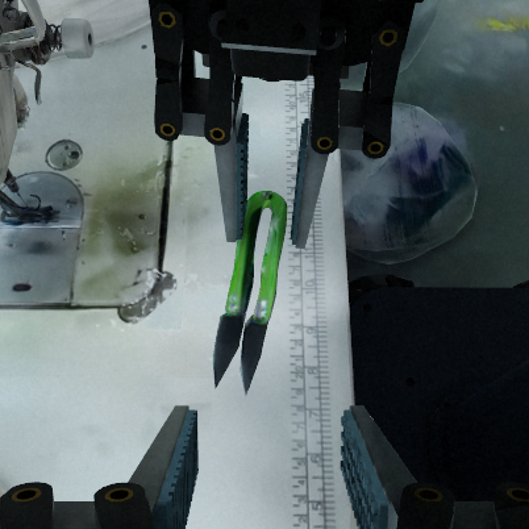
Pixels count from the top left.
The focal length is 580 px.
(1) how far is the hand from the sewing machine plate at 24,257 at the finger tips
A. 7.0 cm
B. 3.7 cm
C. 13.4 cm
D. 25.5 cm
Solution: D. 25.5 cm
(2) Which way must you shift to be aligned with the green handled thread snips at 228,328: left or right?
A. left
B. right
Solution: A. left
(3) What's the approach distance from the fingertips to the green handled thread snips?
A. 8.3 cm
B. 16.4 cm
Solution: A. 8.3 cm
(4) In the image, to point at the green handled thread snips, up or down for the end effector?
A. down
B. up
Solution: B. up
(5) I need to line up with the sewing machine tension knob. How far sideways?
A. 9.1 cm to the right
B. 9.1 cm to the left
Solution: B. 9.1 cm to the left
(6) The point at 53,34 on the left side of the tool?
A. Yes
B. No
Solution: A. Yes
(7) Looking at this frame, should the TCP go left to align with the point at 195,41?
A. Yes
B. No
Solution: A. Yes
